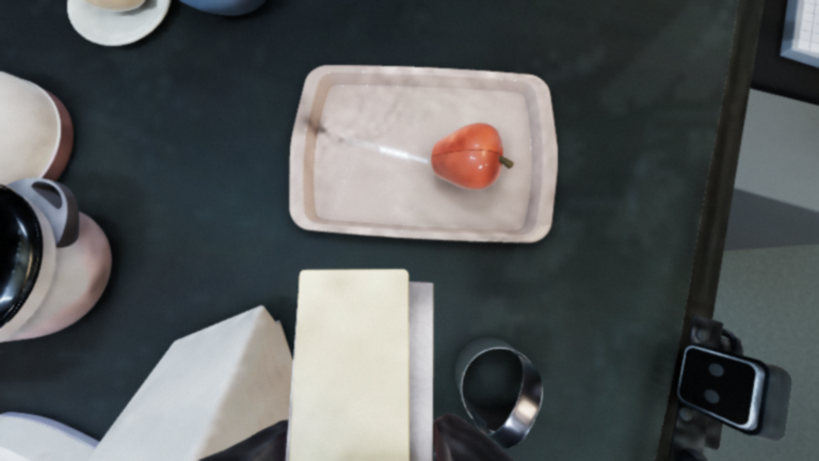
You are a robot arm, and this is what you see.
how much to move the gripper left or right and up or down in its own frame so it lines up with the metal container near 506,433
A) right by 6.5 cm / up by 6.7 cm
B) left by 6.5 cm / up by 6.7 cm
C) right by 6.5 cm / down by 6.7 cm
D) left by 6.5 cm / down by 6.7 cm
C
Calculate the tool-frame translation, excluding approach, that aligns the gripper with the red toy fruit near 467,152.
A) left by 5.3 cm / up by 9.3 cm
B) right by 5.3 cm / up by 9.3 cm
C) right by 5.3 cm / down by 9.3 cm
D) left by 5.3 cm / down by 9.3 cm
B
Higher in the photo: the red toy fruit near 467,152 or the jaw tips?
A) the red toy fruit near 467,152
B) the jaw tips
A
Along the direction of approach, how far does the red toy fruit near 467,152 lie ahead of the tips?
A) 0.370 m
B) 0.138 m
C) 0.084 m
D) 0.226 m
B
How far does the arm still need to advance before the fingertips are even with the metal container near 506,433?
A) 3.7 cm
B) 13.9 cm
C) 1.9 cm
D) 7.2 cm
D
